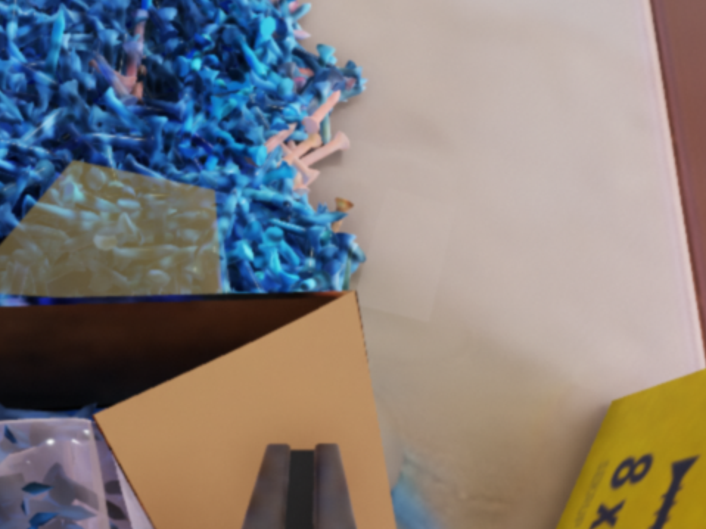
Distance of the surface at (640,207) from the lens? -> 16.8 inches
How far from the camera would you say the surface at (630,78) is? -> 17.7 inches
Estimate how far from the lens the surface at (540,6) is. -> 17.6 inches
